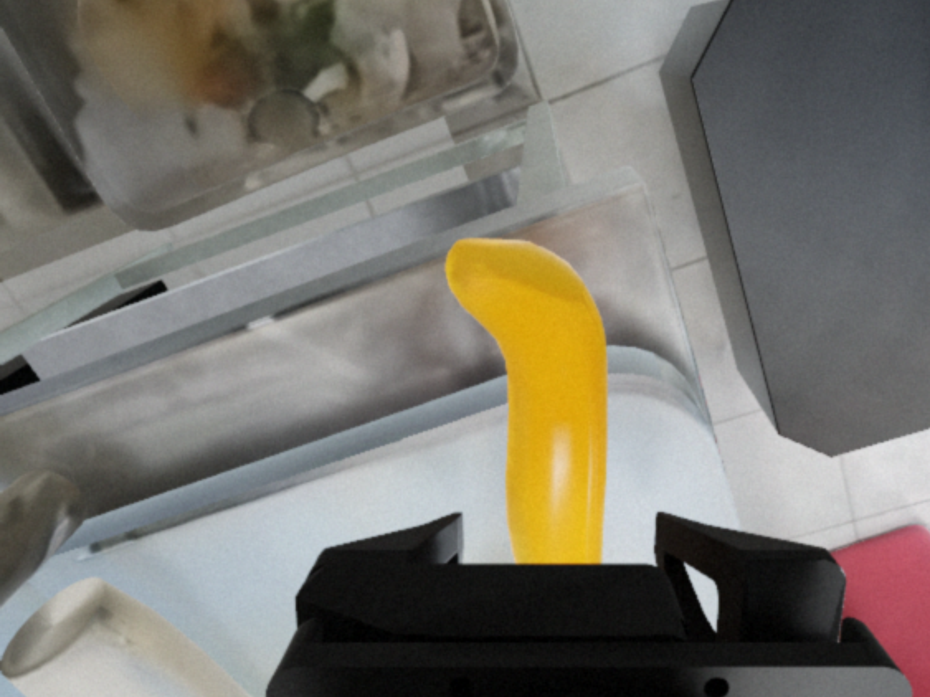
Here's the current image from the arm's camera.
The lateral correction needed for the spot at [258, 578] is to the left.
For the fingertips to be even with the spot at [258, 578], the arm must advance 2.3 cm.
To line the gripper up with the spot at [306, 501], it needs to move 8.4 cm to the left.
